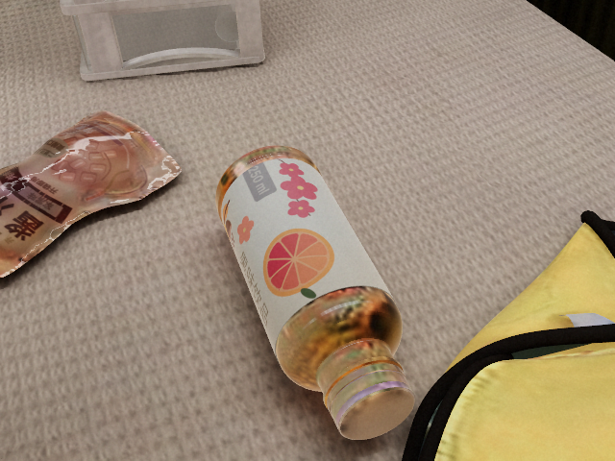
1. How far back from the lens is the brown pouch seen at (113, 159), in cm? Reply in plain English.
Maybe 49.7 centimetres.
2. How far back from the lens is the spot at pixel (256, 323), in cm? Reply in plain English.
Maybe 40.8 centimetres.
3. How far back from the lens is the spot at pixel (512, 62), in cm? Reply in plain English.
Maybe 60.3 centimetres.
4. How far back from the lens is the spot at pixel (12, 253), in cm? Reply in plain English.
Maybe 44.0 centimetres.
5. How far back from the lens is the spot at pixel (61, 319), in cm? Reply in plain English.
Maybe 41.5 centimetres.
